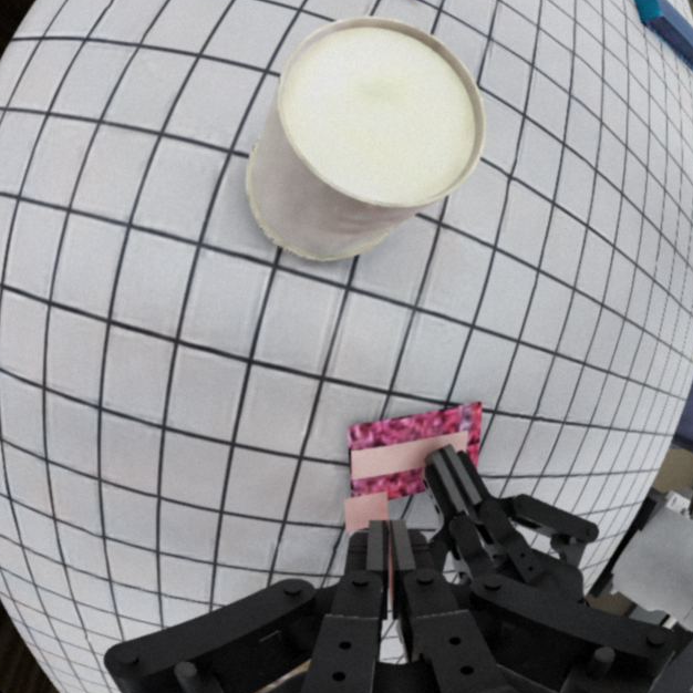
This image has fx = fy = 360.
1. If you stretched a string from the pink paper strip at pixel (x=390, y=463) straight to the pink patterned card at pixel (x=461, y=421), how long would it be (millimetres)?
50 mm
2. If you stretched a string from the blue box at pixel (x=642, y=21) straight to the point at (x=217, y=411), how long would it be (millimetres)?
544 mm
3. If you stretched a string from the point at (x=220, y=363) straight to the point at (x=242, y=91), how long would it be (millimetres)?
135 mm
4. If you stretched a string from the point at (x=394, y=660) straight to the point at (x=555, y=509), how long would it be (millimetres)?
265 mm
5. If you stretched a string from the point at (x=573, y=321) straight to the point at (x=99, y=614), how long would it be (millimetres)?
430 mm
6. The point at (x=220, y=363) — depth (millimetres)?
168 mm
